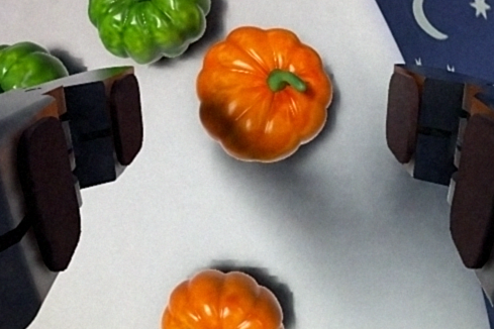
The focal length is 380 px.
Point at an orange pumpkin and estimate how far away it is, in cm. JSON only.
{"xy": [276, 76], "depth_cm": 19.8}
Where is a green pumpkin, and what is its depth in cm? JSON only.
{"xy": [136, 19], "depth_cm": 20.5}
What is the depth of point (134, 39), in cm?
21.1
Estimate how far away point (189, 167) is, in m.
0.261
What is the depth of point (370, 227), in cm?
26.5
